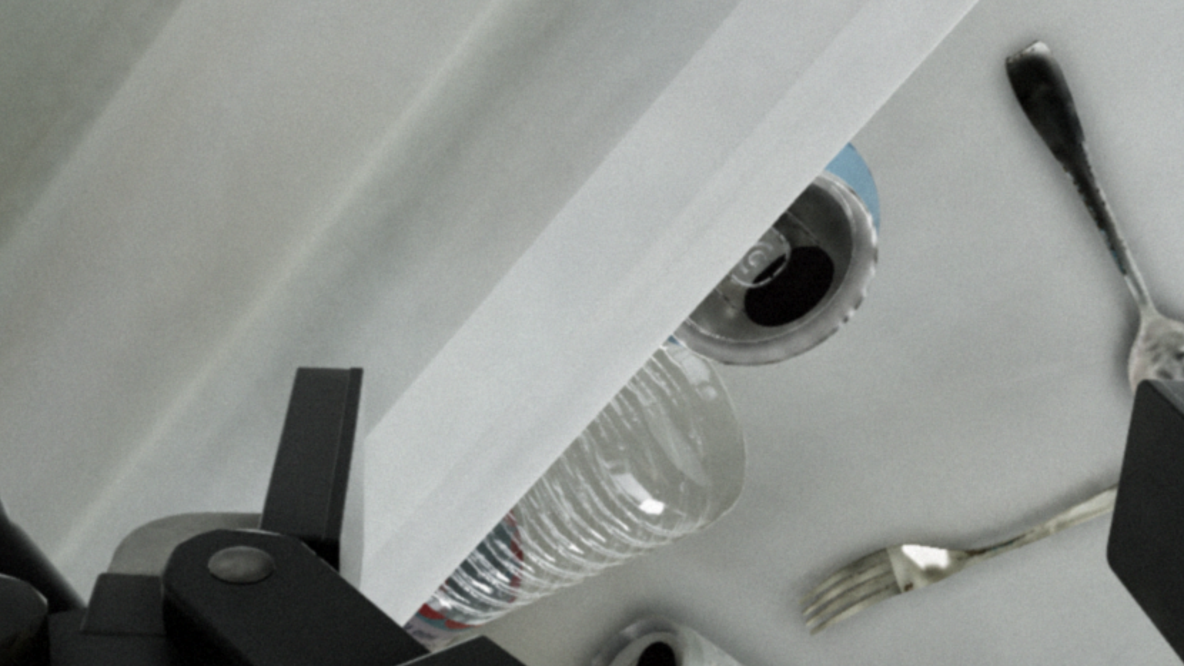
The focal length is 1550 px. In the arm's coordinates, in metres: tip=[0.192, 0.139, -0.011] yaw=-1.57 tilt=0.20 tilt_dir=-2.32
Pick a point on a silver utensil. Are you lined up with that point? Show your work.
Silver utensil: pixel (945, 561)
Where the gripper would land: (632, 249)
Offset right in the image ~ 0.198 m
Offset up in the image ~ -0.257 m
Image right, in the arm's axes = (cos(yaw), sin(yaw)) = (cos(-1.57), sin(-1.57)) = (0.001, -1.000)
Image up, in the arm's axes = (-sin(yaw), cos(yaw)) = (1.000, 0.001)
Move = offset right * image right + offset up * image up = 0.198 * (0.001, -1.000) + (-0.257) * (1.000, 0.001) = (-0.257, -0.198) m
New position = tip + move = (0.192, 0.139) + (-0.257, -0.198) = (-0.065, -0.059) m
Distance to move = sqrt((-0.257)**2 + (-0.198)**2) = 0.324 m
Lined up (within 0.02 m)? 0.324 >= 0.02, so no
